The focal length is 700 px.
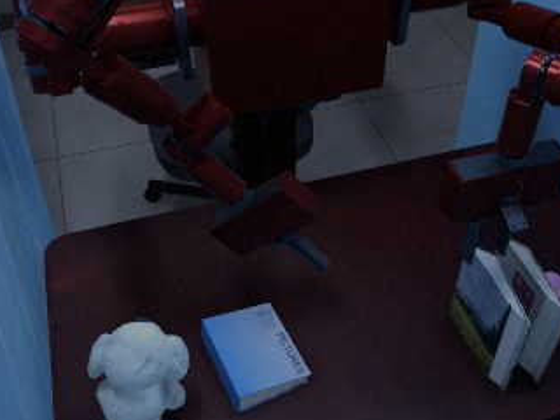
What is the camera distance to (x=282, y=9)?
1.053 metres

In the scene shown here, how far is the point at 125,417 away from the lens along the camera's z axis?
0.983m

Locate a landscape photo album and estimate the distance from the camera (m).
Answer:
[492, 308], 1.048 m

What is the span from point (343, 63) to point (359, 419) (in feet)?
1.860

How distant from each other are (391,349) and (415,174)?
440 mm

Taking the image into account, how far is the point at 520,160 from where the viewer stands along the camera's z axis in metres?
0.852

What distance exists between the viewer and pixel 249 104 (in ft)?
3.806

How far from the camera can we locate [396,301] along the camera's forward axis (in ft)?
4.038

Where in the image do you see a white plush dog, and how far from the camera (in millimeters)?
(133, 357), 940 millimeters

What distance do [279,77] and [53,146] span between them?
1.773 metres

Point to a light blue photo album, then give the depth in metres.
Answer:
(251,361), 1.111 metres

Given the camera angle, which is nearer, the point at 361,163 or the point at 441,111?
the point at 361,163

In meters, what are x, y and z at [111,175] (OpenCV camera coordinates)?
(-0.607, -0.126, 2.573)

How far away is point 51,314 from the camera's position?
1.230 metres

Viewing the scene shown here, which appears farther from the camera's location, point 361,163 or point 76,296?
point 361,163

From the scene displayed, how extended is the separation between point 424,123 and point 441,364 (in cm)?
176.2

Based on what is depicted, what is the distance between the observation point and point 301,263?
129.7cm

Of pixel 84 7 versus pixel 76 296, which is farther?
pixel 76 296

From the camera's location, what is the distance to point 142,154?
2653 millimetres

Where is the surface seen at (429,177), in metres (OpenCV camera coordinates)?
(0.315, -0.069, 1.455)
